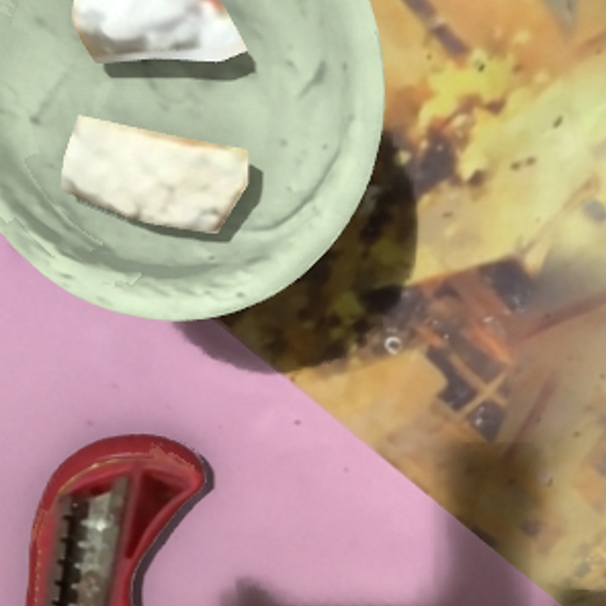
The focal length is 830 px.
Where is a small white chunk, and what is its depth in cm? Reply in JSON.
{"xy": [154, 19], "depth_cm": 14.0}
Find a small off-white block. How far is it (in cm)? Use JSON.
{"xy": [162, 160], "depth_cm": 14.9}
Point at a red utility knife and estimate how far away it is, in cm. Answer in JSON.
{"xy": [72, 580], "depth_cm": 28.1}
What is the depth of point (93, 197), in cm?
15.6
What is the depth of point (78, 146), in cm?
14.9
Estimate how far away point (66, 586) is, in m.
0.282
